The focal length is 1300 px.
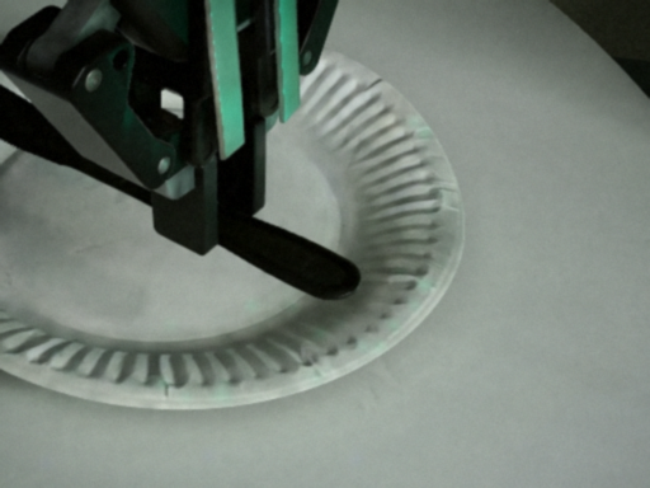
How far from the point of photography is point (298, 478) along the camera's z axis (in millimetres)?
416

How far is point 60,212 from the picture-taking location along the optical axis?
0.500 metres

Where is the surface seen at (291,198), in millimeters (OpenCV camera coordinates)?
(-13, -18, 518)

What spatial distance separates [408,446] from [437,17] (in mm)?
275

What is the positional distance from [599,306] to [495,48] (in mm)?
177

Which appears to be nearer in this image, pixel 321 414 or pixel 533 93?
pixel 321 414

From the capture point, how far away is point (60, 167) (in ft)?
1.710

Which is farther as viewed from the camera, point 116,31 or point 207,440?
point 207,440

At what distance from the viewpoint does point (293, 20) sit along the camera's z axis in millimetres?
377

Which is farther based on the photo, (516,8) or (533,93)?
(516,8)

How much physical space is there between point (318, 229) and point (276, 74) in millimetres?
120

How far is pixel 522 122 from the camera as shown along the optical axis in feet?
1.888

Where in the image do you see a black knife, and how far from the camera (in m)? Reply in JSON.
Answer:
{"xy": [276, 248], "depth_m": 0.413}

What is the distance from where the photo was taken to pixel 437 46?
0.617 m

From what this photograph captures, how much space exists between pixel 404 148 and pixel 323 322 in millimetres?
102

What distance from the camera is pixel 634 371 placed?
46.5 centimetres

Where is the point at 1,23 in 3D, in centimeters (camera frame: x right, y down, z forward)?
(-15.0, -10.2, 60.1)

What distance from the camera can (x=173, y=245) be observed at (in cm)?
49.1
